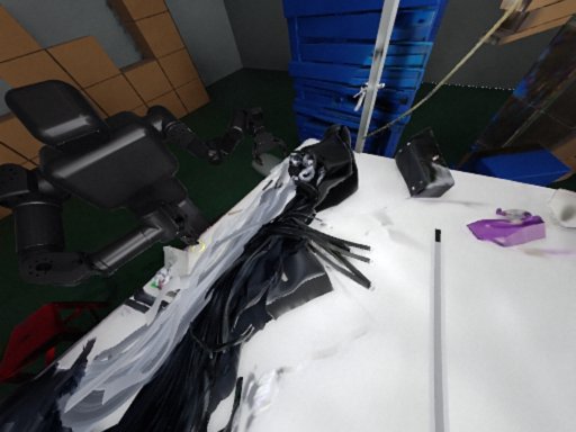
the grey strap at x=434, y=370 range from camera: 49.6 centimeters.
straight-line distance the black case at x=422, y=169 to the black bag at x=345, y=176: 32.0 centimeters.
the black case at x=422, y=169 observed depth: 77.0 centimeters.
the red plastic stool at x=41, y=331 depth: 108.6 centimeters.
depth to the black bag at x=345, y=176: 80.7 centimeters.
